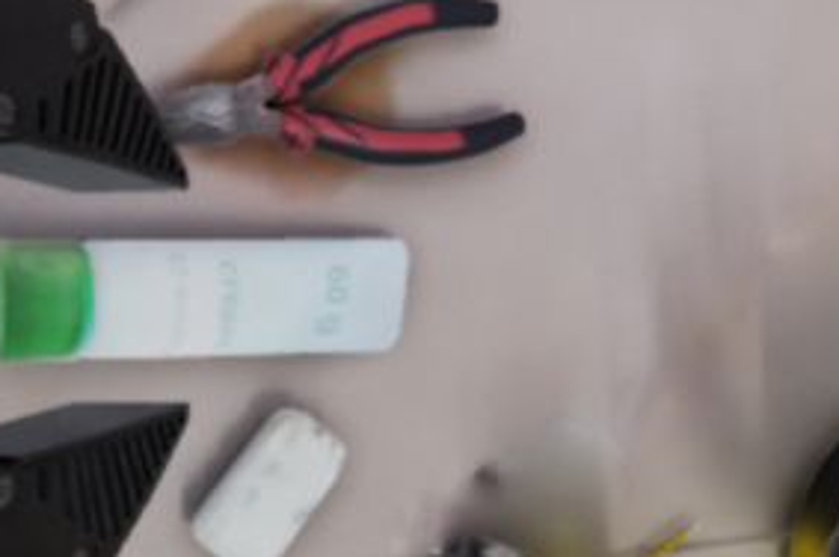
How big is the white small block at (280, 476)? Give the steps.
Physical size ≈ 4.9 cm
Endpoints: (221, 556), (320, 425)
Apparent size = sqrt((320 - 221)^2 + (556 - 425)^2) = 164 px
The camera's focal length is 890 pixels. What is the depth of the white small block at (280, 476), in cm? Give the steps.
Depth = focal length * physical size / apparent size = 890 * 4.9 / 164 = 26.6 cm
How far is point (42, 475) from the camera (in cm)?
14.4
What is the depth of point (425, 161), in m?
0.31
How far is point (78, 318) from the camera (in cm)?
23.4
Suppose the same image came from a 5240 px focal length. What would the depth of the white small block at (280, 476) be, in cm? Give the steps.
Depth = focal length * physical size / apparent size = 5240 * 4.9 / 164 = 156.6 cm
